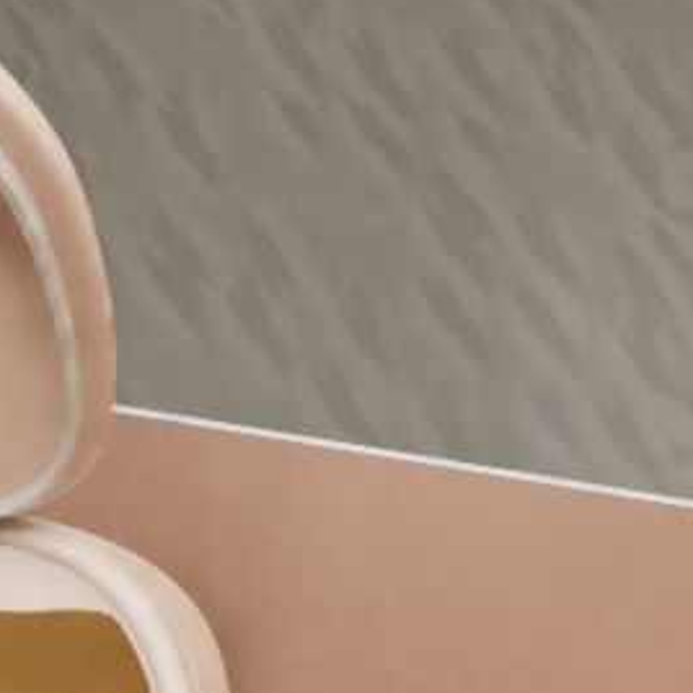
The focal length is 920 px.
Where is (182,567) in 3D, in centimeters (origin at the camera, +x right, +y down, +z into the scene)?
(-5.1, 7.0, 27.9)

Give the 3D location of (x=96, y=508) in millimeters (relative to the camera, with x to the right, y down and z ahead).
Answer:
(-79, 52, 281)

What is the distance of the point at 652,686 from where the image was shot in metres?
0.283

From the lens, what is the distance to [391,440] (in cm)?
99.1

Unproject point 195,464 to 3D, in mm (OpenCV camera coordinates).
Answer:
(-48, 38, 288)

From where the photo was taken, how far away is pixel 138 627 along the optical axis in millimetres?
151

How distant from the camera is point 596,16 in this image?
114.1 cm

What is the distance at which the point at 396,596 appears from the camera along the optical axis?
0.283 m

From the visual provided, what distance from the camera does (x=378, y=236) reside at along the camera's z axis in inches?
41.30

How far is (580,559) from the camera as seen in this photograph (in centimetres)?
29.1

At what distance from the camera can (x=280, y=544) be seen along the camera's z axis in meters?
0.284

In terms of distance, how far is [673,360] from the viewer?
3.420 ft
